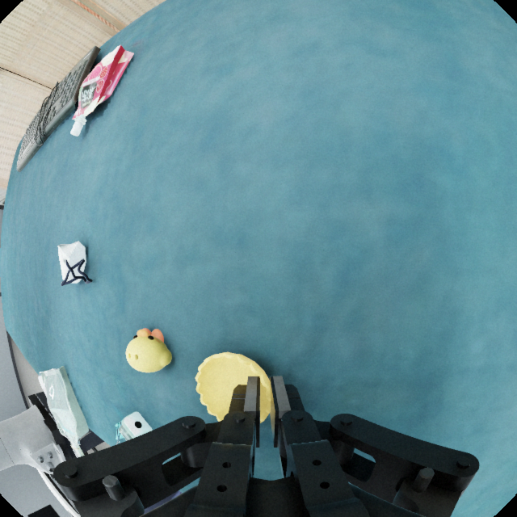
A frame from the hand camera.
TCP aim correction toward the yellow animal toy (metres)	0.08 to the left / 0.01 up
the light green dustpan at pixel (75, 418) fingertip range (metres)	0.33
